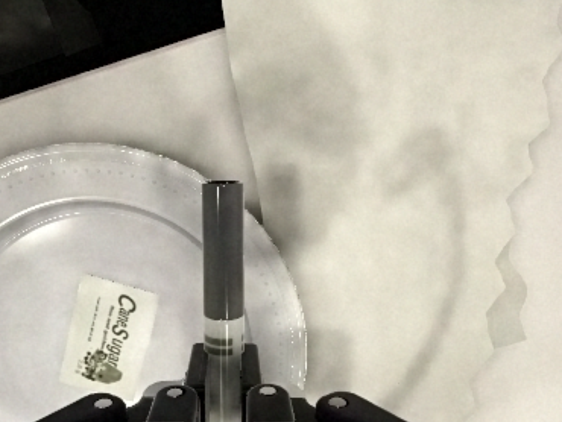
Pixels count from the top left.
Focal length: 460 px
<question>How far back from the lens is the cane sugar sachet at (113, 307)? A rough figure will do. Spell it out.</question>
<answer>Twenty centimetres.</answer>
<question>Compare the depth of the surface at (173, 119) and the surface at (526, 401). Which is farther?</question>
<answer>The surface at (526, 401).</answer>
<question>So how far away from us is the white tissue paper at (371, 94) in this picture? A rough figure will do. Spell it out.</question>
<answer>Twenty-one centimetres.</answer>
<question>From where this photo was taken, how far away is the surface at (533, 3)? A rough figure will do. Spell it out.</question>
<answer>Twenty-one centimetres.</answer>
